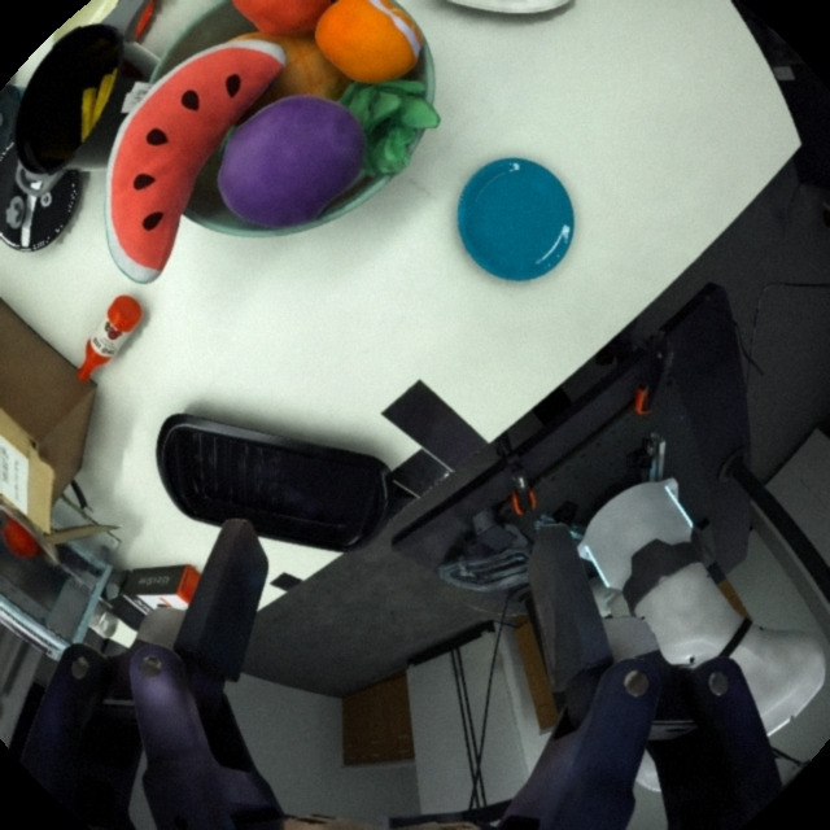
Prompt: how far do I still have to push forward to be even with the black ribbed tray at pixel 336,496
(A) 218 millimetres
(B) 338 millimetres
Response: (A) 218 millimetres

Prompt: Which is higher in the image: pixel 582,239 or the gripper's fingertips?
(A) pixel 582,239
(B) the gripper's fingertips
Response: (A) pixel 582,239

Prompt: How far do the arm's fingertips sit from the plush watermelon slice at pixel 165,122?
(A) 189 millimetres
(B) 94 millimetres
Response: (A) 189 millimetres

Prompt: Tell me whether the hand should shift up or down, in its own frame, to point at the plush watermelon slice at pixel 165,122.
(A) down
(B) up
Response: (B) up

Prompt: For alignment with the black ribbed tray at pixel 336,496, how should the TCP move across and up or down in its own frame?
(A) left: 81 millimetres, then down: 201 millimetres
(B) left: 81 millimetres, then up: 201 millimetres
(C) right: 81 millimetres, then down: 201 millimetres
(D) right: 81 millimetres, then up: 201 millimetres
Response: (A) left: 81 millimetres, then down: 201 millimetres

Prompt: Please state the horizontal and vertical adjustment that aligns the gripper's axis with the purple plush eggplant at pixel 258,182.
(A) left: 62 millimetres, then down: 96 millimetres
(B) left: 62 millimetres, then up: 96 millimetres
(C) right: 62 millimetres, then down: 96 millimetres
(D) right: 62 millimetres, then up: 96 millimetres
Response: (B) left: 62 millimetres, then up: 96 millimetres

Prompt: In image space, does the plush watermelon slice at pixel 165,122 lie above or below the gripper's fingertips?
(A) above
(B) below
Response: (A) above

